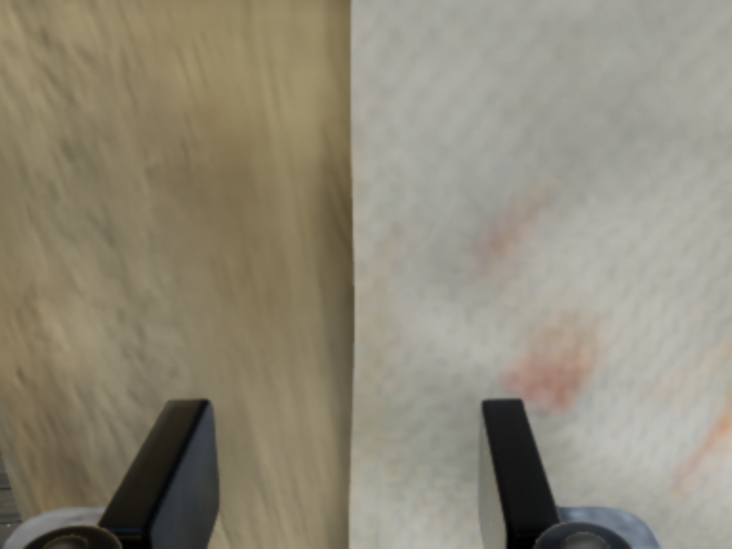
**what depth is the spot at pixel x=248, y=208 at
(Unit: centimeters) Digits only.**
15.3

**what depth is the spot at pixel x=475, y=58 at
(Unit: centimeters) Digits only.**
14.1

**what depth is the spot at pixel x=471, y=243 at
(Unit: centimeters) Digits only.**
15.2

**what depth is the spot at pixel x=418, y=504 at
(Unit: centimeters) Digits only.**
17.0

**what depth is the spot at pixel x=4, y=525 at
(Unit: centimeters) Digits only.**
124.5

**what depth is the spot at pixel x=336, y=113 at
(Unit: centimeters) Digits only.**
14.7

